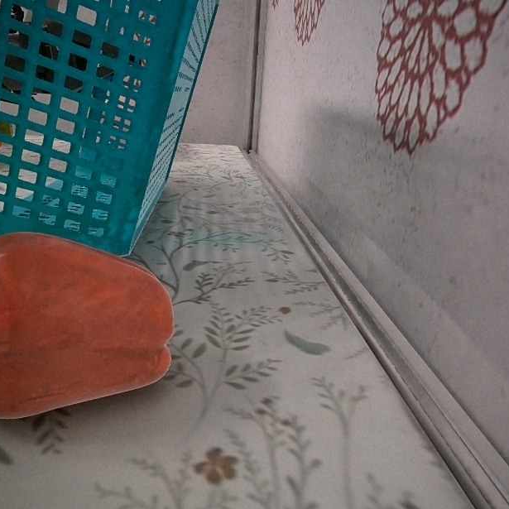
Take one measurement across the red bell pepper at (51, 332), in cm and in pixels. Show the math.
Real size: about 6.1 cm
Edges: (25, 231), (70, 404)
Apparent size = sqrt((70 - 25)^2 + (404 - 231)^2) = 179 px
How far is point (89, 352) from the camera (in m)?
0.151
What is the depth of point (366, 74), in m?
0.394
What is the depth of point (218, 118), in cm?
100.8
